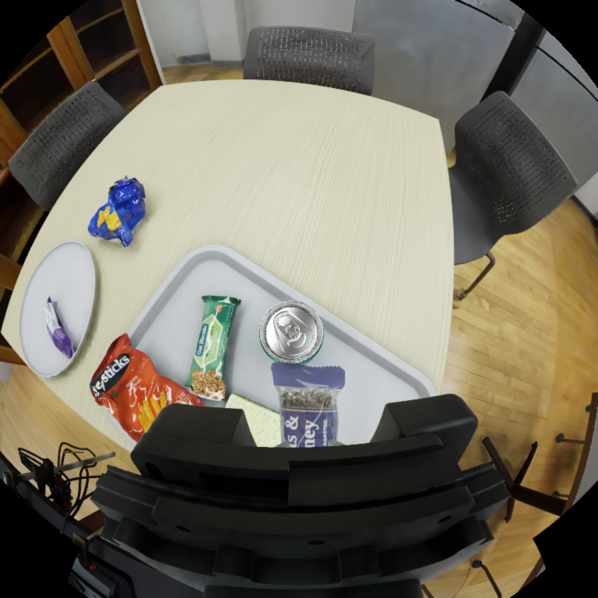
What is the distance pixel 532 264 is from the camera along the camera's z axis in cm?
118.5

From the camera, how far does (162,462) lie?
3.4cm

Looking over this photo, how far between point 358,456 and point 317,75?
1.026 m

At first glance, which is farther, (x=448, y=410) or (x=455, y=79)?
(x=455, y=79)

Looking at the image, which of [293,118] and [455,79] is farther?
[455,79]

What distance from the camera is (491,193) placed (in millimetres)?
644

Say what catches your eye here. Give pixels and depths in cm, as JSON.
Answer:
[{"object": "green snack bar", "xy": [200, 377], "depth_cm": 27.5}, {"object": "gray chair", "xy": [479, 230], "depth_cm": 72.9}, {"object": "nut bar", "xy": [311, 394], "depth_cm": 14.5}, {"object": "blue chip bag", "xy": [120, 215], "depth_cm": 31.6}, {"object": "green soda can", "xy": [304, 332], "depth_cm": 21.4}]

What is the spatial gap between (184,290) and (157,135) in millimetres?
442

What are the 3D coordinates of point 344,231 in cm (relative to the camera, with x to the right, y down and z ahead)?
(6.9, -10.2, 36.8)

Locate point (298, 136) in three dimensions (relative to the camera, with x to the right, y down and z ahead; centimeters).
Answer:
(-0.1, -33.0, 43.9)

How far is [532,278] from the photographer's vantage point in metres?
1.153

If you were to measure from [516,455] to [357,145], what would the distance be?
167.1cm

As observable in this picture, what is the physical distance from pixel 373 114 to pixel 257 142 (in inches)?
11.91

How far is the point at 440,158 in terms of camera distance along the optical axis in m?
0.439

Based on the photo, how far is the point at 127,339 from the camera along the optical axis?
26.3 centimetres

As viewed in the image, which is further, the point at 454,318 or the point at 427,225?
the point at 454,318

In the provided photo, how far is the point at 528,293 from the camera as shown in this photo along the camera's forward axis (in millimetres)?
1120

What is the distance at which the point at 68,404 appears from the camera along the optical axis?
10.71 inches
